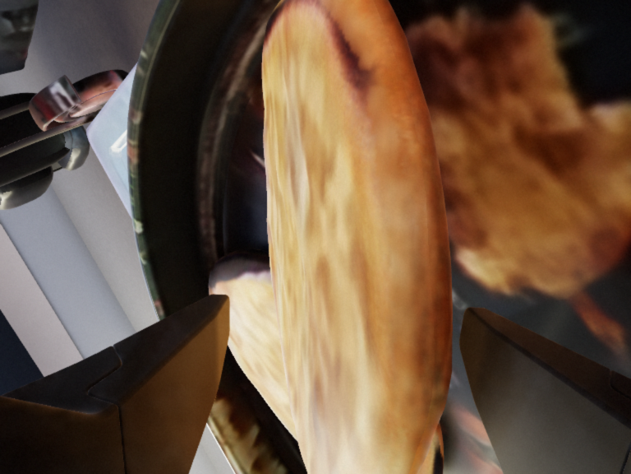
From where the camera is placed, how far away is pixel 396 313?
0.087 metres

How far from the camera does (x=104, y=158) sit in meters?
0.515

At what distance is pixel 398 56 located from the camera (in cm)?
9.4

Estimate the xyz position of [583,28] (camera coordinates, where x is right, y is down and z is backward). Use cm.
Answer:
(7.8, -6.0, -13.6)

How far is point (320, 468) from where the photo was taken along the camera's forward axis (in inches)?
5.84

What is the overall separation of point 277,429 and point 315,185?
34.1 cm

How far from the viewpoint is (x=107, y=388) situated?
0.199 ft

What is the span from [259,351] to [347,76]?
27.4cm

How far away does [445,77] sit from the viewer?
17.1 centimetres

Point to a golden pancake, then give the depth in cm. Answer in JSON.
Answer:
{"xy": [333, 62], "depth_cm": 10.5}

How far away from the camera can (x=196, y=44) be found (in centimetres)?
20.6

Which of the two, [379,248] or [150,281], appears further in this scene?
[150,281]

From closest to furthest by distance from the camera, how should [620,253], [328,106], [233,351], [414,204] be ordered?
[414,204] < [328,106] < [620,253] < [233,351]

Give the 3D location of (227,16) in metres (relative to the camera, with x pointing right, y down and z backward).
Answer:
(-0.037, -0.093, -0.199)

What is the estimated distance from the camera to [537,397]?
78 mm

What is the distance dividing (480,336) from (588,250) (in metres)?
0.093

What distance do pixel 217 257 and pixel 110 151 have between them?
0.760ft

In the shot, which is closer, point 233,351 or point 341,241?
point 341,241
